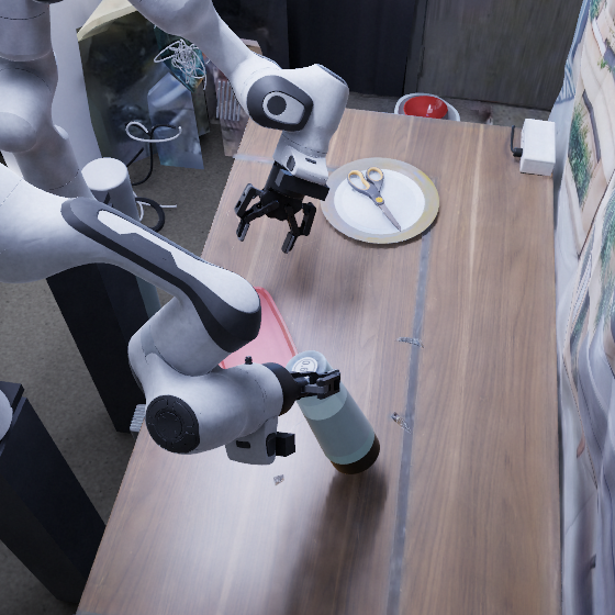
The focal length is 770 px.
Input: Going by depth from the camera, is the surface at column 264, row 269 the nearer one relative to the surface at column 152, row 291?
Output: yep
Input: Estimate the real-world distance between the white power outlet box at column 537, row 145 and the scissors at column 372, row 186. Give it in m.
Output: about 0.4 metres
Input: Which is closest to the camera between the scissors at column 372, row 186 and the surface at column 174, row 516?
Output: the surface at column 174, row 516
